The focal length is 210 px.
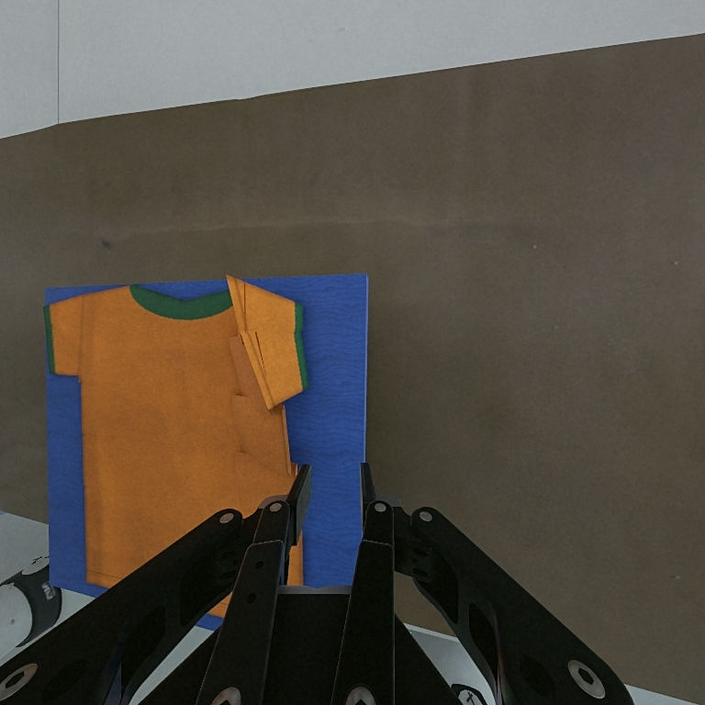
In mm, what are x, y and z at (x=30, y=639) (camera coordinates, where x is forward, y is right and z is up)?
(403, -612, -546)

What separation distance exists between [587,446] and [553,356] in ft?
0.400

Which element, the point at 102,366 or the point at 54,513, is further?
the point at 54,513

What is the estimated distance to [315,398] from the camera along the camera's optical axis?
0.797ft

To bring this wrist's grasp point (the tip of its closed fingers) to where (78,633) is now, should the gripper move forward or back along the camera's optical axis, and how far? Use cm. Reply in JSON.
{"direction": "back", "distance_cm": 8.7}

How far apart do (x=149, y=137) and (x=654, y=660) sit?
1062 millimetres

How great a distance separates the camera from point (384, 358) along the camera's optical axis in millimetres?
314

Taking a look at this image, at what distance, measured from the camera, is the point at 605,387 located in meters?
0.267

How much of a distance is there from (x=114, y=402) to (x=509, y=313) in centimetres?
54.8

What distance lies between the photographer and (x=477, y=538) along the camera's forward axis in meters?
0.297

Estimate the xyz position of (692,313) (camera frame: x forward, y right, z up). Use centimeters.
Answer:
(25.1, 40.2, 4.6)

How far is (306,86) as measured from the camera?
0.322 m

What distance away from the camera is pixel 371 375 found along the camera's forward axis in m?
0.318

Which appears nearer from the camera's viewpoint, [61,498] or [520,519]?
[520,519]

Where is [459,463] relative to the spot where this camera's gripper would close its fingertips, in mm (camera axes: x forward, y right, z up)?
(160, 162, -74)

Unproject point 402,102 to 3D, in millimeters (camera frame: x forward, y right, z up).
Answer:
(299, 71, 353)

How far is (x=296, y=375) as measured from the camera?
0.738 feet

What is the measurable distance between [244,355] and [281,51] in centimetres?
48.1

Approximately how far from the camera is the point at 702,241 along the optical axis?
248mm

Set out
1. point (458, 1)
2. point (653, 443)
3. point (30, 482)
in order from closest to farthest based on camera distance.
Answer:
1. point (653, 443)
2. point (458, 1)
3. point (30, 482)

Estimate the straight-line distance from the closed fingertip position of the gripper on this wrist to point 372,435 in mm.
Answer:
190

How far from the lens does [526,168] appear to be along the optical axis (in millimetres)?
278

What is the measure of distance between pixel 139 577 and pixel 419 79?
0.527 metres

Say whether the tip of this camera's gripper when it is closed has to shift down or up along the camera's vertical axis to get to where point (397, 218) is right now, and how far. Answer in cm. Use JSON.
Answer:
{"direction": "up", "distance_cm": 27.8}

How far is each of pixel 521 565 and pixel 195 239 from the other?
0.701 metres

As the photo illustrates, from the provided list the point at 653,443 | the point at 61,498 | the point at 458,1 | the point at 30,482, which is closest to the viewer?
the point at 653,443
